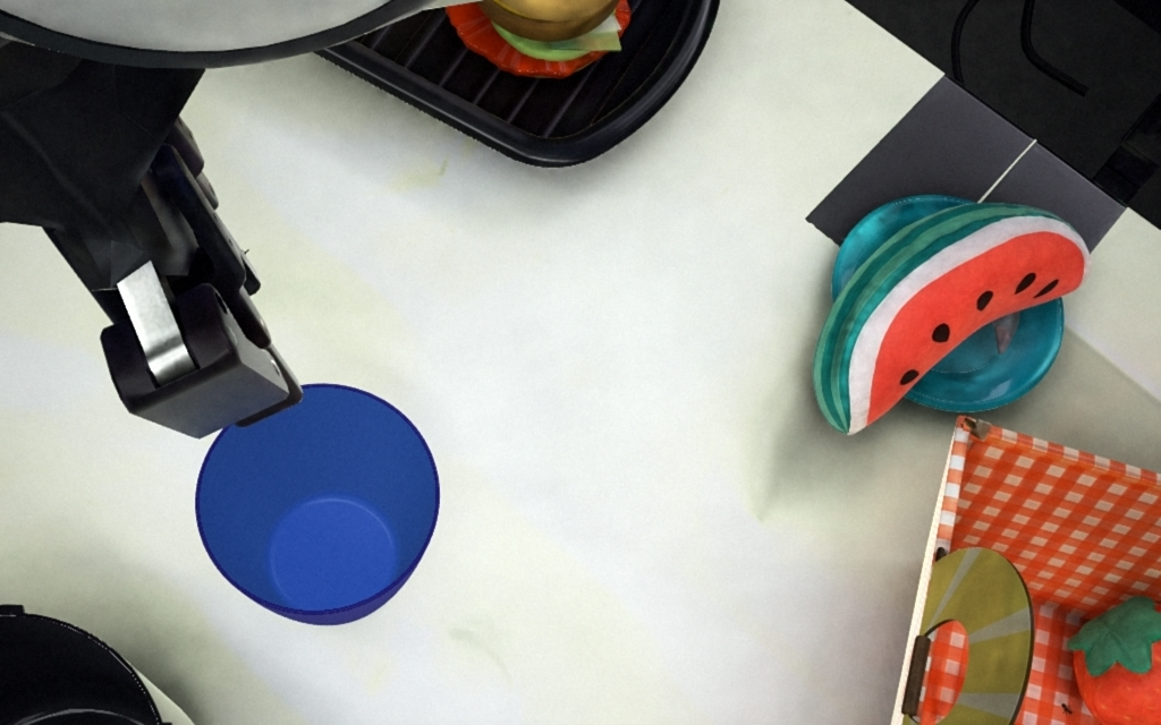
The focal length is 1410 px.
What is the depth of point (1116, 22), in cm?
165.6
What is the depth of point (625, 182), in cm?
60.2
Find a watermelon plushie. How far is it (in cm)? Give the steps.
Position in the image: (932, 258)
Edge pixels: (813, 373), (1056, 215)
Span in pixels = sqrt((1056 - 813)^2 + (373 - 215)^2) = 290 px
Real span ≈ 11.9 cm
Depth = focal length * real span / span in pixels = 1410 * 11.9 / 290 = 57.9 cm
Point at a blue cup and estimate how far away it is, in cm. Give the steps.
Position in the image: (331, 467)
Edge pixels: (209, 446), (423, 553)
Span in pixels = sqrt((423 - 209)^2 + (553 - 446)^2) = 239 px
Real span ≈ 8.2 cm
Depth = focal length * real span / span in pixels = 1410 * 8.2 / 239 = 48.4 cm
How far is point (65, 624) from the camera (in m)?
0.42
